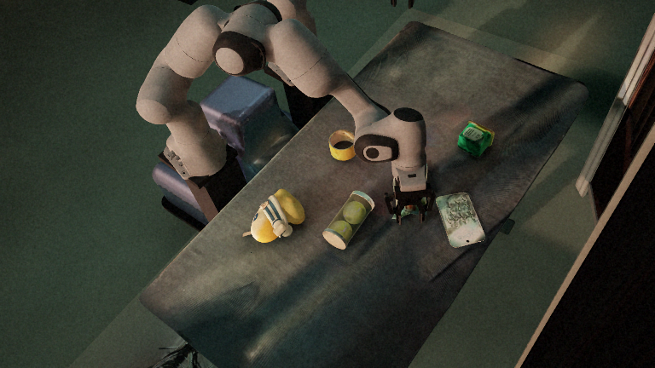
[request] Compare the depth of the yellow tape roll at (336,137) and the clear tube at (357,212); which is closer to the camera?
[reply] The clear tube
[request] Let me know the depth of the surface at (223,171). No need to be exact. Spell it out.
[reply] One hundred sixty-six centimetres
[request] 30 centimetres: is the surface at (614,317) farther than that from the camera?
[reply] Yep
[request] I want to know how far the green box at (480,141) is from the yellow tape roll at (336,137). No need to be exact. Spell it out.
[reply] Forty-four centimetres
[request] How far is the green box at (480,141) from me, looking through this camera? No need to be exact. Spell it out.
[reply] One hundred fifty-two centimetres
